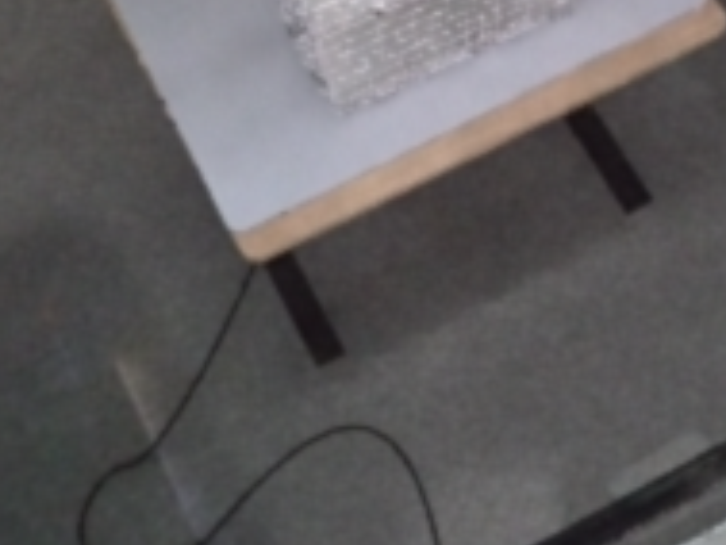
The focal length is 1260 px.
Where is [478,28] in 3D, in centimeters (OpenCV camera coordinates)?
(16.7, -34.4, 179.4)

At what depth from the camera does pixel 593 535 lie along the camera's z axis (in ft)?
4.53

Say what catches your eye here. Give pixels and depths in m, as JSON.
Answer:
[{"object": "white wire basket", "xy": [363, 5], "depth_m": 1.655}]

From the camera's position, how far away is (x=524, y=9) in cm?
185.2

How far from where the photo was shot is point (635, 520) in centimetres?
137.2

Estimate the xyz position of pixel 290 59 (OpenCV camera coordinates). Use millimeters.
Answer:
(-100, -308, 1876)

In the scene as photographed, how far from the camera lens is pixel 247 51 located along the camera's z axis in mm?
1889

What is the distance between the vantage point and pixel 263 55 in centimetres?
188.4

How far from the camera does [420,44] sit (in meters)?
1.76

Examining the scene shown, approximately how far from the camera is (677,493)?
137.9cm

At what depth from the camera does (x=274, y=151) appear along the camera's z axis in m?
1.82
